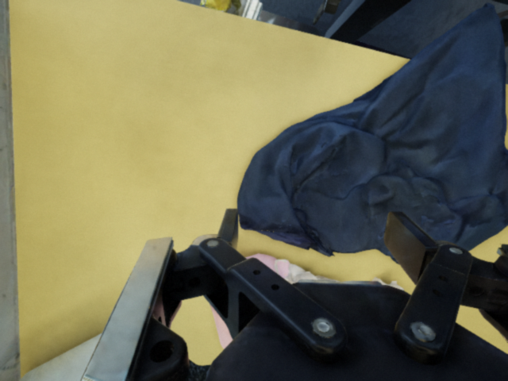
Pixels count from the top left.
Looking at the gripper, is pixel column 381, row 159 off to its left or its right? right
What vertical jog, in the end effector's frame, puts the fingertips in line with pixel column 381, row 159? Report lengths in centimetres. down: 2.5
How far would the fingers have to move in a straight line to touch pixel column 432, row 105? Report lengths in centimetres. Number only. 30.9
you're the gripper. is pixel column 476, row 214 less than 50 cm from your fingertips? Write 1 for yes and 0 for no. 1
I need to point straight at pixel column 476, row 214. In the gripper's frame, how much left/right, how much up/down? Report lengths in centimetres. right: 29.0 and down: 10.6
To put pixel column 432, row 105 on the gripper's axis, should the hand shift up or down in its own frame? up
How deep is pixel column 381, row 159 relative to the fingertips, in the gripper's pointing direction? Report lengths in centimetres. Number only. 22.3
